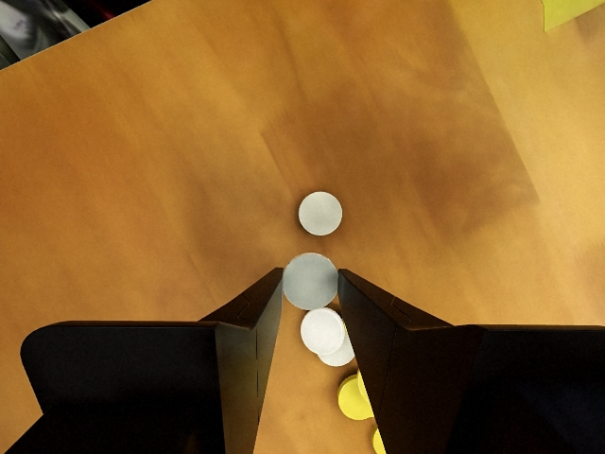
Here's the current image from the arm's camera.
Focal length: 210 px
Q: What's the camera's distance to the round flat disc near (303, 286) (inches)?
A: approx. 4.1 in
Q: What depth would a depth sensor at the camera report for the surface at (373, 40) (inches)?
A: approx. 5.6 in
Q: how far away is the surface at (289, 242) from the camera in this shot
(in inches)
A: approx. 5.6 in
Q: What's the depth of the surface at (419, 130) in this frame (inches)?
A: approx. 5.7 in
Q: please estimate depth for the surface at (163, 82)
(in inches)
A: approx. 5.3 in
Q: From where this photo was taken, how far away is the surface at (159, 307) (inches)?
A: approx. 5.5 in
